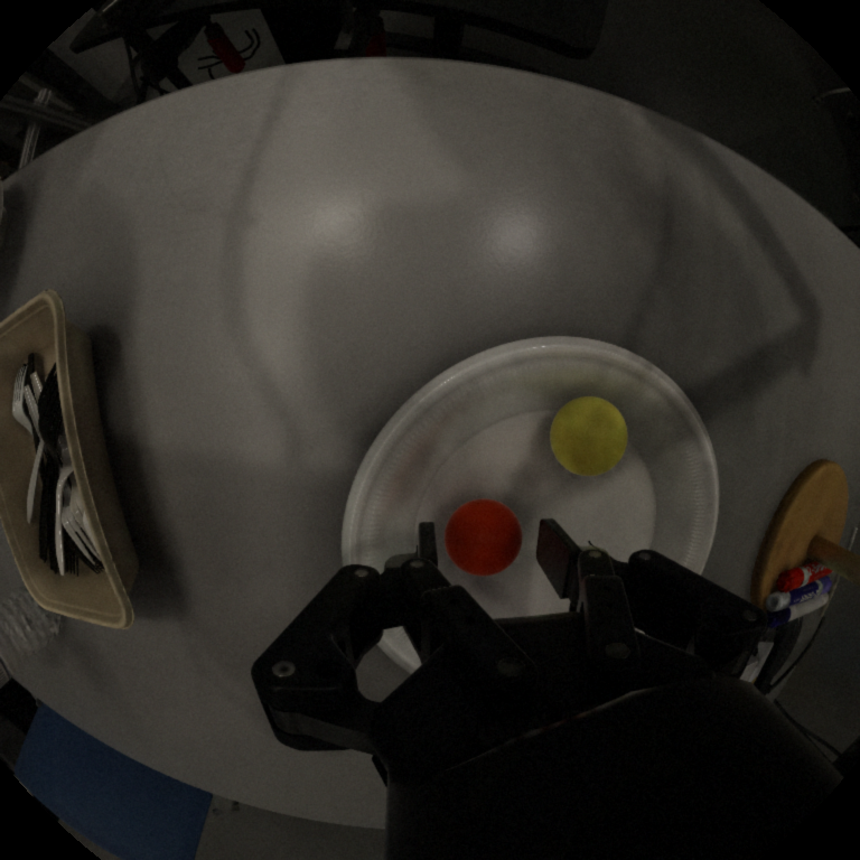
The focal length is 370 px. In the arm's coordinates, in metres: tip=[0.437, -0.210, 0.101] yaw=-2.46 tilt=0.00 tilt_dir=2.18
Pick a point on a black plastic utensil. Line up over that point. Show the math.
Black plastic utensil: at (44, 548)
Where the gripper would land: (476, 512)
Gap right in the picture ≈ -0.337 m
Gap up in the picture ≈ -0.049 m
Picture right, in the arm's axes = (cos(yaw), sin(yaw)) = (cos(-2.46), sin(-2.46)) = (-0.777, -0.630)
Picture up, in the arm's axes = (-sin(yaw), cos(yaw)) = (0.630, -0.777)
Move = gap right * picture right + gap up * picture up = -0.337 * (-0.777, -0.630) + (-0.049) * (0.630, -0.777) = (0.231, 0.250) m
Goal = tip + move = (0.437, -0.210) + (0.231, 0.250) = (0.668, 0.040) m
Distance to move = sqrt(0.231^2 + 0.250^2) = 0.340 m
Lined up before the move (within 0.02 m)? 0.340 >= 0.02, so no
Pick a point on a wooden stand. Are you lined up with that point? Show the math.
Wooden stand: at (816, 534)
Where the gripper would land: (476, 512)
Gap right in the picture ≈ 0.342 m
Gap up in the picture ≈ -0.052 m
Picture right, in the arm's axes = (cos(yaw), sin(yaw)) = (cos(-2.46), sin(-2.46)) = (-0.777, -0.630)
Picture up, in the arm's axes = (-sin(yaw), cos(yaw)) = (0.630, -0.777)
Move = gap right * picture right + gap up * picture up = 0.342 * (-0.777, -0.630) + (-0.052) * (0.630, -0.777) = (-0.298, -0.175) m
Goal = tip + move = (0.437, -0.210) + (-0.298, -0.175) = (0.139, -0.385) m
Distance to move = sqrt((-0.298)^2 + (-0.175)^2) = 0.346 m
Lined up (within 0.02 m)? 0.346 >= 0.02, so no
